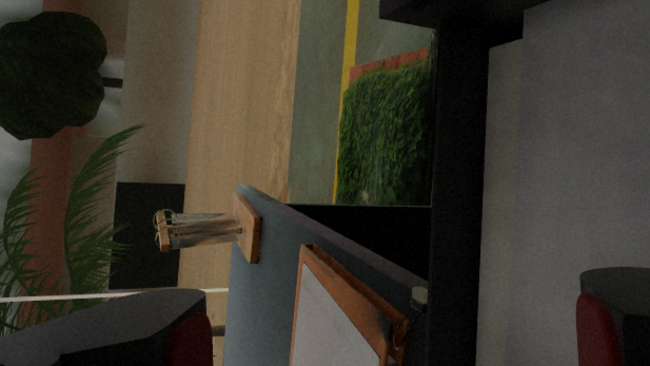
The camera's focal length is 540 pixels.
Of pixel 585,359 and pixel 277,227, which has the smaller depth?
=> pixel 585,359
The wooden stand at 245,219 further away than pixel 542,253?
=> yes
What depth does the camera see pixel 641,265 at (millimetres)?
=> 191 mm
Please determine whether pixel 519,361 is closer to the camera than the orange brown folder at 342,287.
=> yes
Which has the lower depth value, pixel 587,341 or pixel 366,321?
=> pixel 587,341
